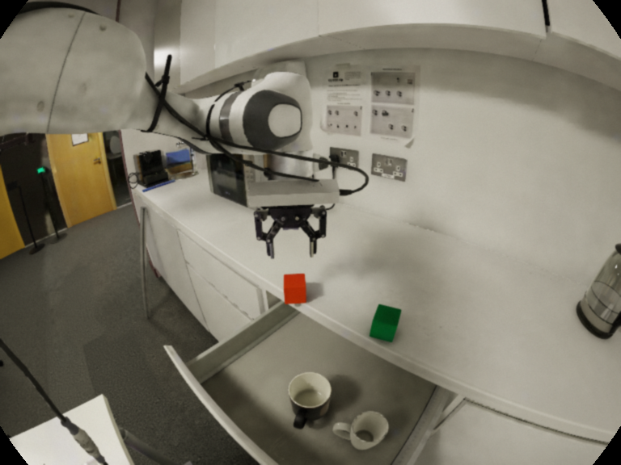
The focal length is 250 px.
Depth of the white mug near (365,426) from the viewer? 42.1 cm
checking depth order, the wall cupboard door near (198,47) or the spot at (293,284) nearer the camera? the spot at (293,284)
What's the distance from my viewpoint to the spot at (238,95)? 29.0 cm
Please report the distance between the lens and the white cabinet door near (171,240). 118.3 cm
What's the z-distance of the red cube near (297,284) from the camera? 54.0 cm
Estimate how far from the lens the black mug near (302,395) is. 51.4 cm
